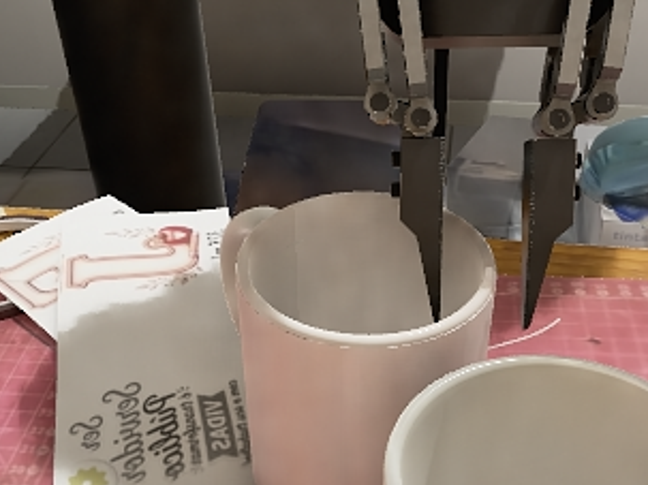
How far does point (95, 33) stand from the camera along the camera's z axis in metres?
0.73

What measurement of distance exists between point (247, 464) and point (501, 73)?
1949 mm

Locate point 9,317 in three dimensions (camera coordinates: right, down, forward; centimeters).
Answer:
(-15.4, 3.7, 41.7)

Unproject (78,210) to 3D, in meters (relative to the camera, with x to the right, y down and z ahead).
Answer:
(-0.139, -0.018, 0.484)

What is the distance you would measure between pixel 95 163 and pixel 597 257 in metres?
0.53

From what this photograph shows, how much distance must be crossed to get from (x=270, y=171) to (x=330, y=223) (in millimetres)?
1406

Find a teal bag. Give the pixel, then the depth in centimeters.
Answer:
(612, 165), 151.0 centimeters

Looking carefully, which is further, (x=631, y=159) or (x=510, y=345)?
(x=631, y=159)

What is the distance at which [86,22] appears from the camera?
72.3 centimetres

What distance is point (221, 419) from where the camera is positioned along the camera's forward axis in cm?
35.0

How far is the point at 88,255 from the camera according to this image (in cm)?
44.1

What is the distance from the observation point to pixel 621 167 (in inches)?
58.99

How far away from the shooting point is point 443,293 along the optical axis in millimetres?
315

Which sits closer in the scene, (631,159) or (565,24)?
(565,24)

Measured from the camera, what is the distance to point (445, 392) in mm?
228

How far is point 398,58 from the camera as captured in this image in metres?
2.18

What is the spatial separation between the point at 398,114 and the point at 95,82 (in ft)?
1.78
